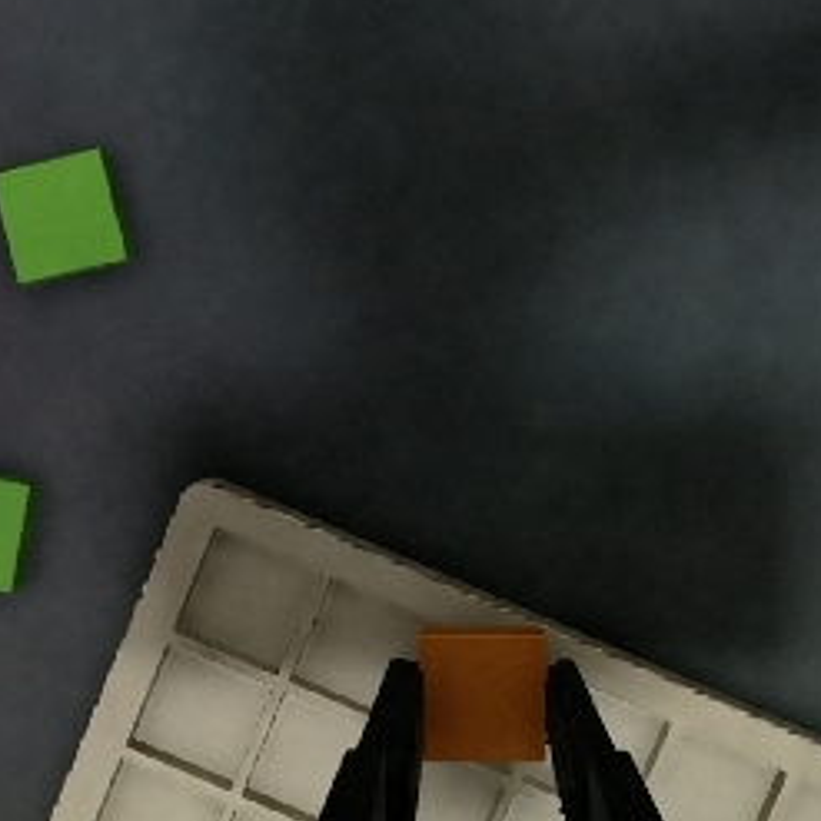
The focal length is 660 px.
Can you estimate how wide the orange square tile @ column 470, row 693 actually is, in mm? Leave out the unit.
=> 24
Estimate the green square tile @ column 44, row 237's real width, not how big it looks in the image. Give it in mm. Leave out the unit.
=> 27
